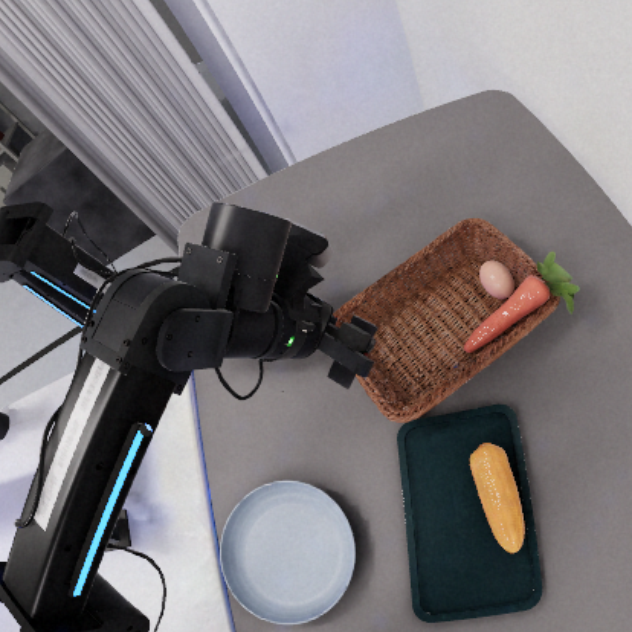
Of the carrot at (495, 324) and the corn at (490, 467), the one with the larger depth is the carrot.
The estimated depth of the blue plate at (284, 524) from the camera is 58.4 cm.
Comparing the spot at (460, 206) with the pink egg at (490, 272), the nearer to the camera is the pink egg at (490, 272).
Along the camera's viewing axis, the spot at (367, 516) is 55.5 cm out.
